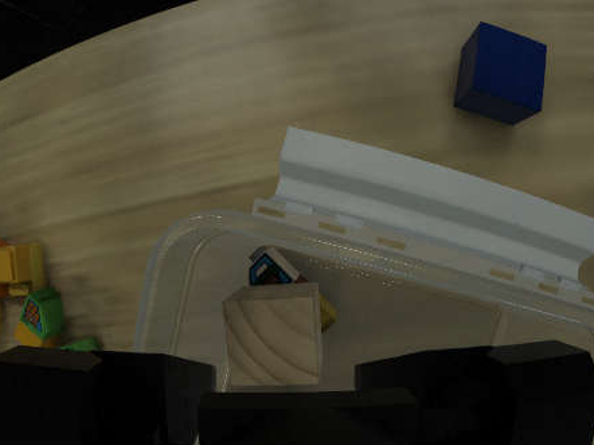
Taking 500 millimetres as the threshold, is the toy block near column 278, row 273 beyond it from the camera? no
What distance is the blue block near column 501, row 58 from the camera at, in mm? 242 millimetres
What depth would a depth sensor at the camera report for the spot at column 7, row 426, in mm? 79 millimetres
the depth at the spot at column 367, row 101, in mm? 302 millimetres
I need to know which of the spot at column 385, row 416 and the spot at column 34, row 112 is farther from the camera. the spot at column 34, row 112
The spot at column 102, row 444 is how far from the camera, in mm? 98 millimetres
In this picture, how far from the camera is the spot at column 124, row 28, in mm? 320 millimetres
